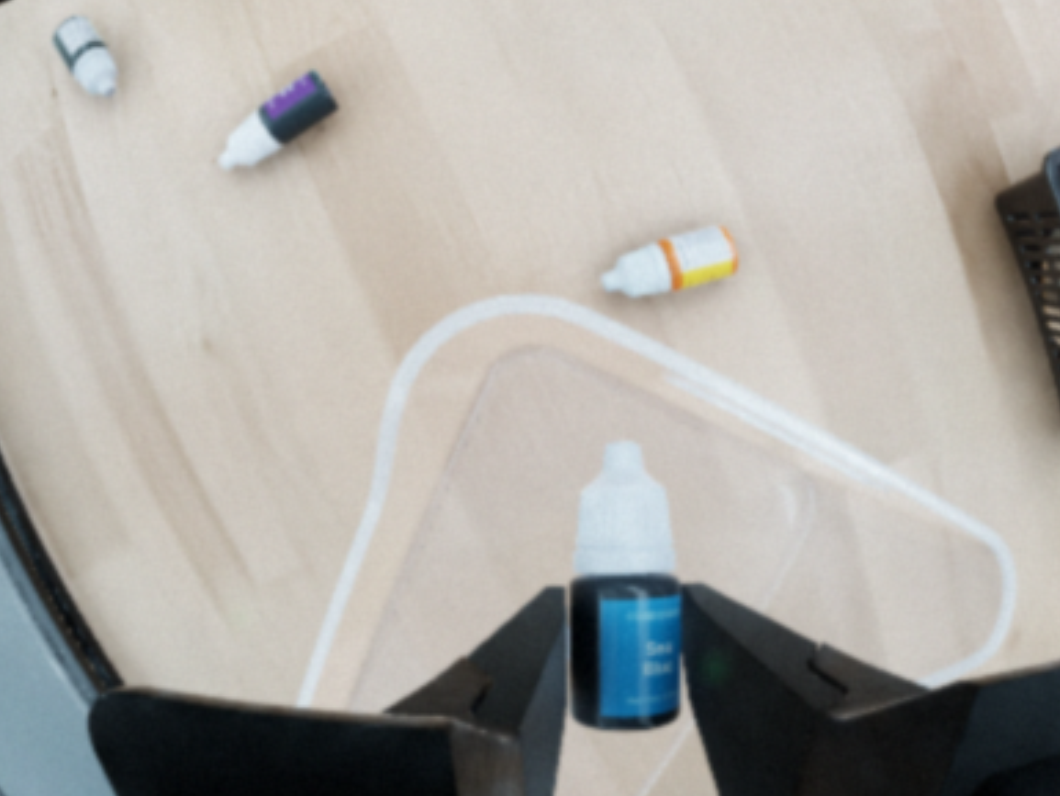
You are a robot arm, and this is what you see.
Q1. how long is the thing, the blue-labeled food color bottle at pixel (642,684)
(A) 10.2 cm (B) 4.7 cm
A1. B

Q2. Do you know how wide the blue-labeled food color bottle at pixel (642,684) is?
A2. 1.8 cm

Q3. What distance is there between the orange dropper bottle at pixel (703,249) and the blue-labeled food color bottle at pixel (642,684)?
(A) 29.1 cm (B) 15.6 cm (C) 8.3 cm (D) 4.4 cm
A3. B

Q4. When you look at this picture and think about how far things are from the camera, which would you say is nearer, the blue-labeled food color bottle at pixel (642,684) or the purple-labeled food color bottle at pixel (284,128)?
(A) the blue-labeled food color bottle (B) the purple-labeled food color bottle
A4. A

